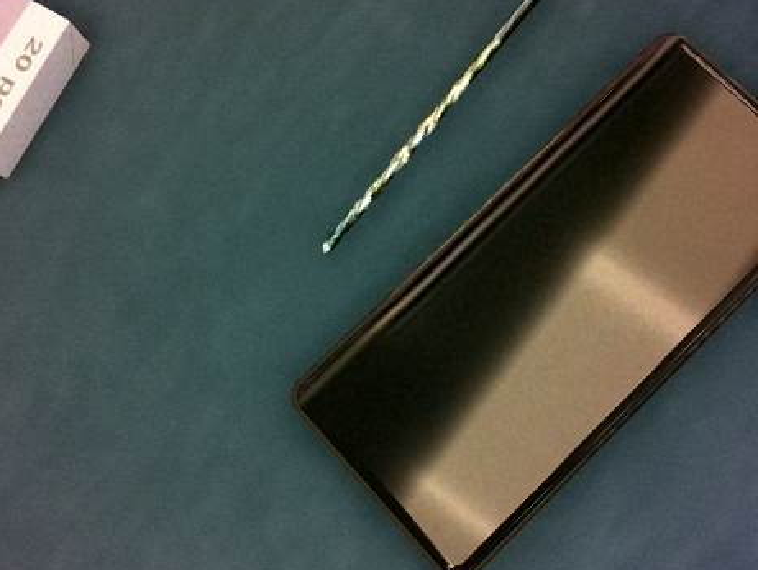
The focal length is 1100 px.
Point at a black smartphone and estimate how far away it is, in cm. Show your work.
Position in the image: (583, 230)
Edges: (475, 209), (652, 395)
Span in the image = √((652 - 475)² + (395 - 209)²) = 257 px
Real span ≈ 7.6 cm
Distance from the camera = focal length · real span / span in the image = 1100 · 7.6 / 257 = 32.5 cm
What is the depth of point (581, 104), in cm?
34.7
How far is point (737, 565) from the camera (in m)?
0.320
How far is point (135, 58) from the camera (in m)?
0.364
